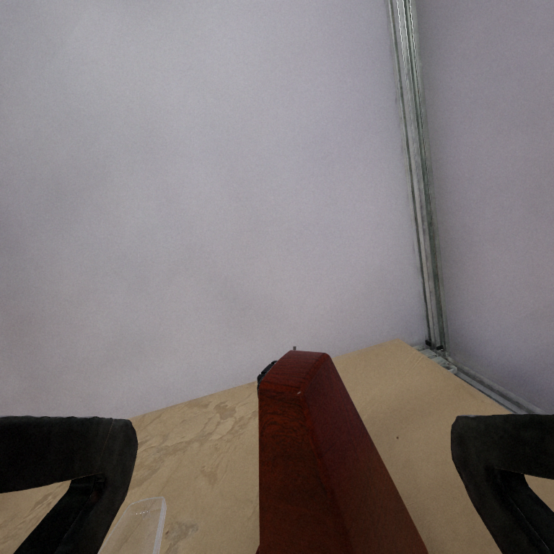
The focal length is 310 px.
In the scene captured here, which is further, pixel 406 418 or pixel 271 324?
pixel 271 324

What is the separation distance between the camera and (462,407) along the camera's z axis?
36.9cm

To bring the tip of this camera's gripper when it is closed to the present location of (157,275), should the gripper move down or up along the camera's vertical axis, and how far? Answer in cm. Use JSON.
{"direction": "up", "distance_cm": 4.4}

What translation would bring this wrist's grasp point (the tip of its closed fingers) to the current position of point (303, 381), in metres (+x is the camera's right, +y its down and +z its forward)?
(0.008, 0.008, 0.068)

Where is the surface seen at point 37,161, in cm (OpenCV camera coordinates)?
(-32.4, -15.7, 41.5)

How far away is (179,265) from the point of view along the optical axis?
47.6 cm

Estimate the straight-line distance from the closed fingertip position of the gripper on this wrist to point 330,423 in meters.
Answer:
0.08

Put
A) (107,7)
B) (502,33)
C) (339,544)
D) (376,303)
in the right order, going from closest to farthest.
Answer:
(339,544) → (502,33) → (107,7) → (376,303)

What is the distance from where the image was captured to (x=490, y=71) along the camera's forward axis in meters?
0.36

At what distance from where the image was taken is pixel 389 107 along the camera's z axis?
1.604ft

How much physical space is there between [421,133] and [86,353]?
623 mm

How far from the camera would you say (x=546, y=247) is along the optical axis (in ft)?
1.14

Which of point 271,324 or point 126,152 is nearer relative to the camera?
point 126,152

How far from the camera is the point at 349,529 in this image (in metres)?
0.14

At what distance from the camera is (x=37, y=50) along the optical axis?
39.2 cm

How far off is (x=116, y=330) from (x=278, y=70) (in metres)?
0.46

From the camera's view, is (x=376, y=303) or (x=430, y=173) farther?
(x=376, y=303)

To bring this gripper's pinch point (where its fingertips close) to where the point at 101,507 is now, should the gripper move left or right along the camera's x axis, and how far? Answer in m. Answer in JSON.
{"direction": "left", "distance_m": 0.040}

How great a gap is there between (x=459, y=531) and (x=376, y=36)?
60.9 cm

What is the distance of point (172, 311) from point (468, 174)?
47.9 cm

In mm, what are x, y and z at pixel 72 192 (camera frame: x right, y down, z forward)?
(-287, -119, 430)

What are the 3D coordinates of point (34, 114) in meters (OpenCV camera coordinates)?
(-0.319, -0.215, 0.404)

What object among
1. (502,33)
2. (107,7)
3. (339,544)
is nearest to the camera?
(339,544)

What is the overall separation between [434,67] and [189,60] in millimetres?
344

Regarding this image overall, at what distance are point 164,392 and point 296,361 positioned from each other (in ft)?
1.41

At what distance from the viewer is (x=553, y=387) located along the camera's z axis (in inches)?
15.05

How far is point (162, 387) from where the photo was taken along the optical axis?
1.674 feet
